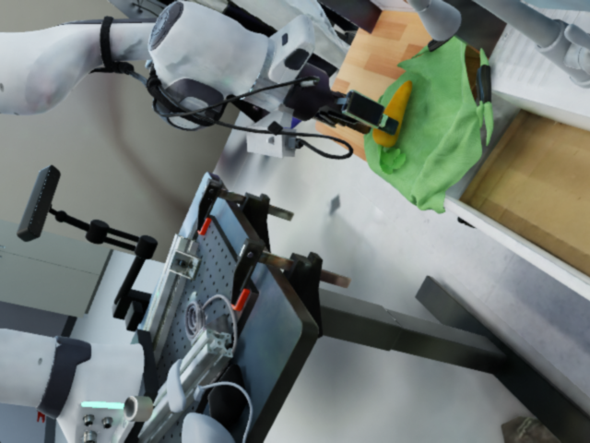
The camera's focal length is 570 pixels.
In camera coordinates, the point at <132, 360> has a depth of 36.9 inches.
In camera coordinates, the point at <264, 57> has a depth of 28.2 inches.
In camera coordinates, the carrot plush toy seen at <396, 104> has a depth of 33.4 inches.
